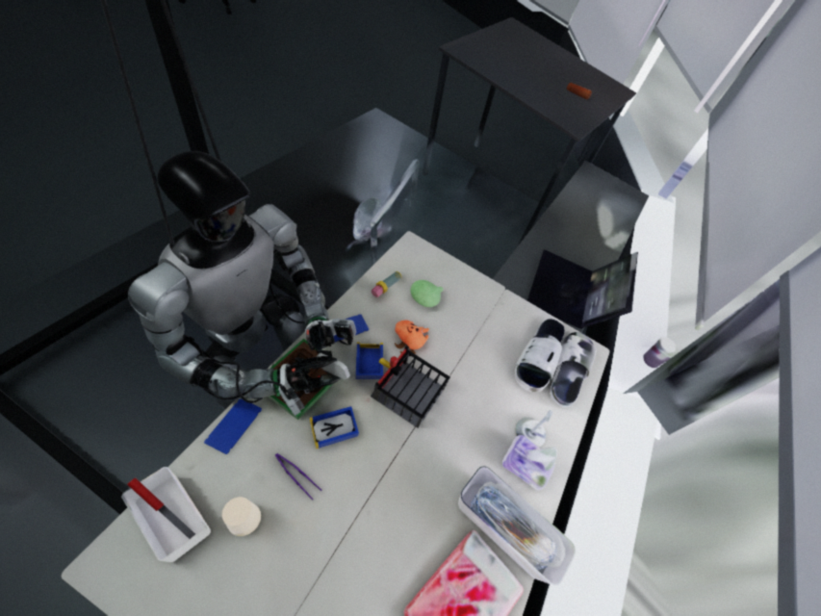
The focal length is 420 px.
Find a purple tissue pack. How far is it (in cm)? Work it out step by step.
Pixel: (523, 458)
Endpoints: (508, 449), (552, 472)
Size in the image = √((552 - 508)² + (472 - 449)²) = 50 px
Physical size ≈ 11.9 cm
Distance = focal length · physical size / size in the image = 420 · 11.9 / 50 = 100.0 cm
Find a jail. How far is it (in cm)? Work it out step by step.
Pixel: (419, 396)
Endpoints: (392, 411), (426, 361)
Size in the image = √((426 - 392)² + (411 - 361)²) = 60 px
Physical size ≈ 15.4 cm
Distance = focal length · physical size / size in the image = 420 · 15.4 / 60 = 107.8 cm
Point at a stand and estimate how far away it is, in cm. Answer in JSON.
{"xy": [525, 430], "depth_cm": 111.9}
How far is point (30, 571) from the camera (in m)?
1.319
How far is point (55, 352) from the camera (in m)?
1.707
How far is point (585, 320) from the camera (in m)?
1.576
